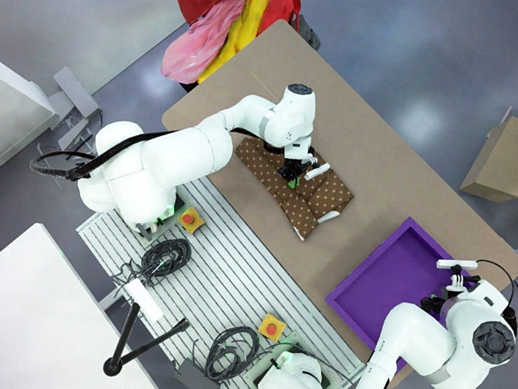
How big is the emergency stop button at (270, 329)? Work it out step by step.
Actual size ≈ 7.8 cm
Endpoints: (266, 337), (277, 317)
Size in the image = √((277 − 266)² + (337 − 317)²) = 23 px
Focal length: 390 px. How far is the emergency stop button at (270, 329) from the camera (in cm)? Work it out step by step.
Distance = focal length × actual size / size in the image = 390 × 7.8 / 23 = 132.3 cm
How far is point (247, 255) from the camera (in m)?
1.437
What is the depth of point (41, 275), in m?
1.452
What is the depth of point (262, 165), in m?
1.319
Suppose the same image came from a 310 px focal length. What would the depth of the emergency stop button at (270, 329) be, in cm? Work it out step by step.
Distance = focal length × actual size / size in the image = 310 × 7.8 / 23 = 105.1 cm
